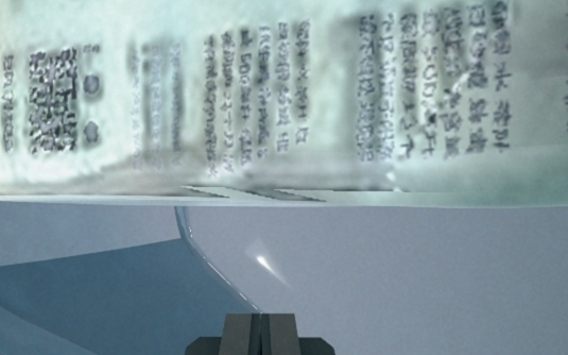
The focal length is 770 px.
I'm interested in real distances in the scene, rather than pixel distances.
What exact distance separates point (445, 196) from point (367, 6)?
0.044 meters

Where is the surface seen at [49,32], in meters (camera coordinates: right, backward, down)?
(-0.066, -0.217, -0.041)

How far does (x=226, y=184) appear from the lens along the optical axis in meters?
0.187

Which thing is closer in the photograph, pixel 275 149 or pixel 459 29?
pixel 459 29

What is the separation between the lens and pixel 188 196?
0.651 ft

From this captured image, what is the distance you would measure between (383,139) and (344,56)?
0.068ft

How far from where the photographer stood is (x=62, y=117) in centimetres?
21.2

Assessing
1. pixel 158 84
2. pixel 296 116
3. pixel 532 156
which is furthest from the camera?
pixel 158 84

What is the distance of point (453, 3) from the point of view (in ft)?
0.510

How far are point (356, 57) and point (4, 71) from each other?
4.51 inches

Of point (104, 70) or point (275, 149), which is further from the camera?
point (104, 70)

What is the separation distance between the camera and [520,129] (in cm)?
14.8

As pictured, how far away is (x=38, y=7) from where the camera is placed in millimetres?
219

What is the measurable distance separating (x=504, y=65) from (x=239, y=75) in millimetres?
62

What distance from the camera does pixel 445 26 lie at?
0.156 m

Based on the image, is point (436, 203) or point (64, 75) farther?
point (64, 75)

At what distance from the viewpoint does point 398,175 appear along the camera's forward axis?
0.530ft

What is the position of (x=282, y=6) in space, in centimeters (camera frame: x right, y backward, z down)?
(0.0, -17.7, -3.9)

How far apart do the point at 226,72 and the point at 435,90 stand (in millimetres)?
53

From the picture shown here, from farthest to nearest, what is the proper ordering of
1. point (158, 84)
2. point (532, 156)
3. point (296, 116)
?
point (158, 84), point (296, 116), point (532, 156)

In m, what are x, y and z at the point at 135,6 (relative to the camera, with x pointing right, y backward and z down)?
(-0.039, -0.200, -0.044)

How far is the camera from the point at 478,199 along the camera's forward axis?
0.158 m
